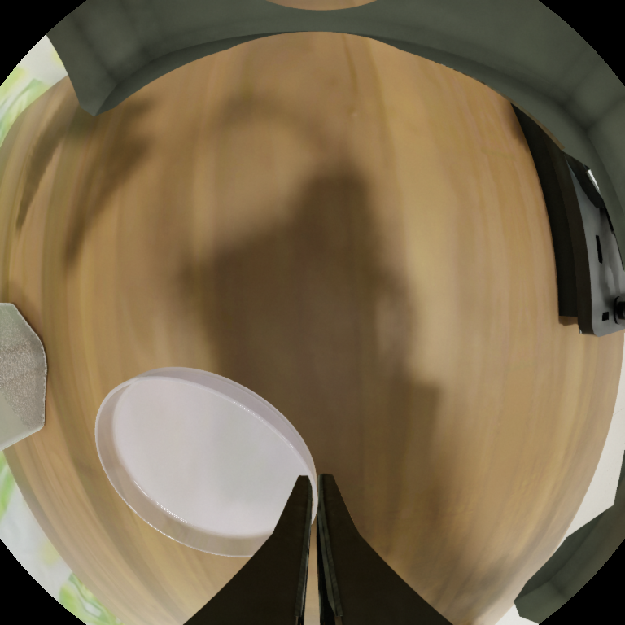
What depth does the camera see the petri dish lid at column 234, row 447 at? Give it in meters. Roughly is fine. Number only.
0.09
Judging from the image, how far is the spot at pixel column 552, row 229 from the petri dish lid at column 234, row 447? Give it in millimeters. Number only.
190
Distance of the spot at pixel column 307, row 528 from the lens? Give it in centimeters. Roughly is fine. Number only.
5
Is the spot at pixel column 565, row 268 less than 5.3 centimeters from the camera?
no
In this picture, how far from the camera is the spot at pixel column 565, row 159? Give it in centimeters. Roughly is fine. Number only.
7
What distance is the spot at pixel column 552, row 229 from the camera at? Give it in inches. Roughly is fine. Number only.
4
